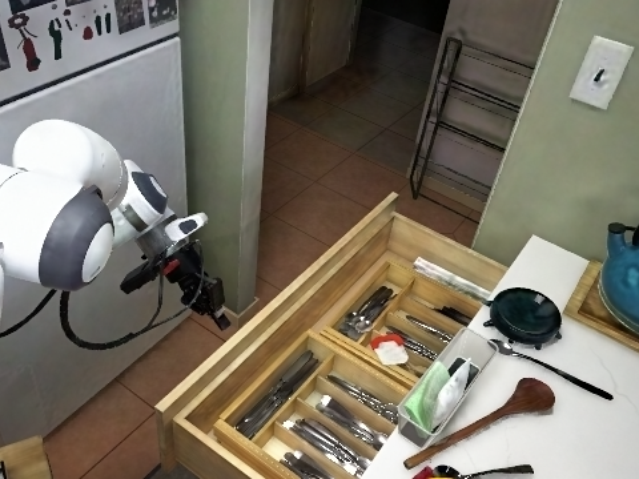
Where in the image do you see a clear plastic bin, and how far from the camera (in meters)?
(487, 350), 1.074 meters

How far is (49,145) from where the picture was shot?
2.287ft

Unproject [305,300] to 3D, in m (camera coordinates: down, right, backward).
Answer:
(0.127, -0.029, -1.308)

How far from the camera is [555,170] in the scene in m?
1.31

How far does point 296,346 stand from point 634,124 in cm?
77.8

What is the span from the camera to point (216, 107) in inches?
70.92

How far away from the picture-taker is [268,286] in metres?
2.47

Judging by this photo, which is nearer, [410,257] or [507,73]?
[410,257]

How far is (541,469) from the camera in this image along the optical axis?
96.5 centimetres

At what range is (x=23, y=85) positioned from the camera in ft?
4.20

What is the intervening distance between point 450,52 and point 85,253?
235.4 centimetres

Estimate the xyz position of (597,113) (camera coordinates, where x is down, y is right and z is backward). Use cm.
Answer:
(-24.2, 53.4, -120.1)

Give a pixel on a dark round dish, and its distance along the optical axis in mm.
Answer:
(538,321), 1172 mm

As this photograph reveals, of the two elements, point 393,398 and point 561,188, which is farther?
point 561,188

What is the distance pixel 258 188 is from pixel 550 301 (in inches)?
41.78

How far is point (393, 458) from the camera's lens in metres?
0.95

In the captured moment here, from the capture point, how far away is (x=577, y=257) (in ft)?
4.49

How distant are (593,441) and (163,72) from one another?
50.29 inches

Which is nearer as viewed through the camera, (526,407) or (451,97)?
(526,407)

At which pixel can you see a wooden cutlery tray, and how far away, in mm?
(270,445), 1164 mm
